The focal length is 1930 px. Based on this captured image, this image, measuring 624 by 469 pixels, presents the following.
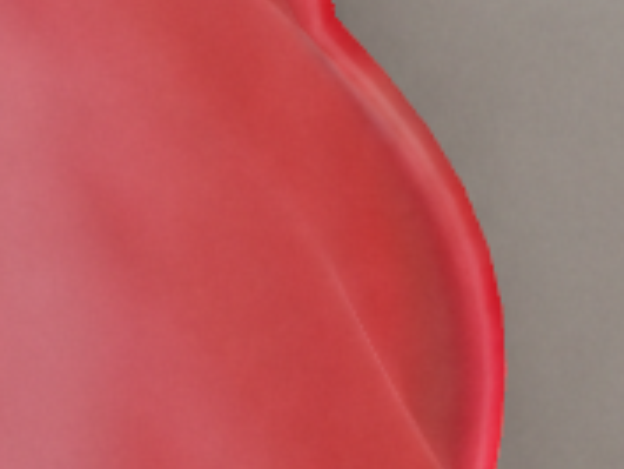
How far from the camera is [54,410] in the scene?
0.177m

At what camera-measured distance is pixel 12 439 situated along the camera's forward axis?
0.180m

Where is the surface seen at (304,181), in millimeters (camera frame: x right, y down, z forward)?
(0, -4, 130)

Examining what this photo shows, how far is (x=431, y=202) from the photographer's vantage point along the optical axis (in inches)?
4.36

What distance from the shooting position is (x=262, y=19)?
0.121 meters

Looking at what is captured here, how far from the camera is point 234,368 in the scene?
15.9 cm

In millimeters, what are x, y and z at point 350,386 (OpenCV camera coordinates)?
(3, 11, 141)

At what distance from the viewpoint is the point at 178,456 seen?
171mm

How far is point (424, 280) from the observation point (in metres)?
0.116

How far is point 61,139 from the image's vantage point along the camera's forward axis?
0.163 m

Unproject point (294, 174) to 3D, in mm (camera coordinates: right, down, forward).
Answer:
(-1, -4, 131)

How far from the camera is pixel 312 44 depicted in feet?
0.359

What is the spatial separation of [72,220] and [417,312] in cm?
5.7

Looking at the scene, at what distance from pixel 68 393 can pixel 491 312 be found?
0.072 metres

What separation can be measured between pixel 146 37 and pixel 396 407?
0.116 feet
